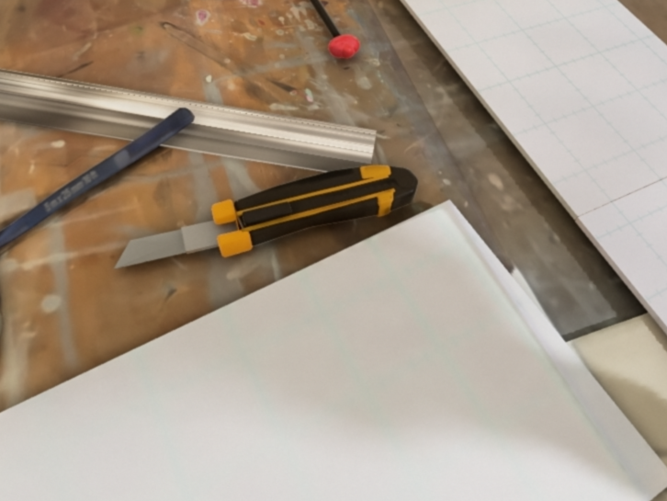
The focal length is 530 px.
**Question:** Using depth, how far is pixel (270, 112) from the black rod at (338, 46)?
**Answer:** Approximately 8.3 cm.

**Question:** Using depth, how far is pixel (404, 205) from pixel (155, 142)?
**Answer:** Approximately 17.9 cm.

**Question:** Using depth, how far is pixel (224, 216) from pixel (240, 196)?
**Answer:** Approximately 3.4 cm.

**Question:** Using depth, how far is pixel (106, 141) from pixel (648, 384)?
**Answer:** Approximately 39.1 cm.

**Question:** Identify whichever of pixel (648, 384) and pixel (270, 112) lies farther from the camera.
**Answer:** Pixel (270, 112).

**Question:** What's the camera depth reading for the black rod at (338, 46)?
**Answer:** Approximately 43.1 cm.

